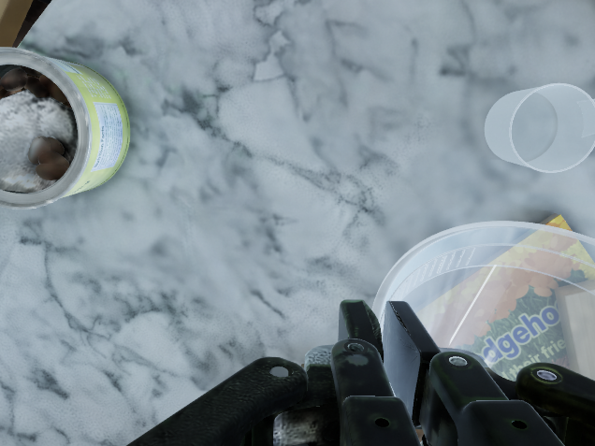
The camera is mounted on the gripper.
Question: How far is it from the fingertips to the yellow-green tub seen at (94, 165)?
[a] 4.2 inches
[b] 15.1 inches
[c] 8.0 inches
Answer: c

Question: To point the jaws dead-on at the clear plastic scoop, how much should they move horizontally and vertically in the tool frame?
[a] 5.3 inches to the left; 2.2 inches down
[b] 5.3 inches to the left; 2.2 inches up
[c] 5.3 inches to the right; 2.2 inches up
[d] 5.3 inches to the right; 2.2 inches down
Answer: c

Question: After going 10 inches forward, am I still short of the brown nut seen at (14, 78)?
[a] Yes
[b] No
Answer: b

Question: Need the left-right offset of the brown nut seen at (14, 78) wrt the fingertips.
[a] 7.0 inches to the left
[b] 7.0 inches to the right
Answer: a

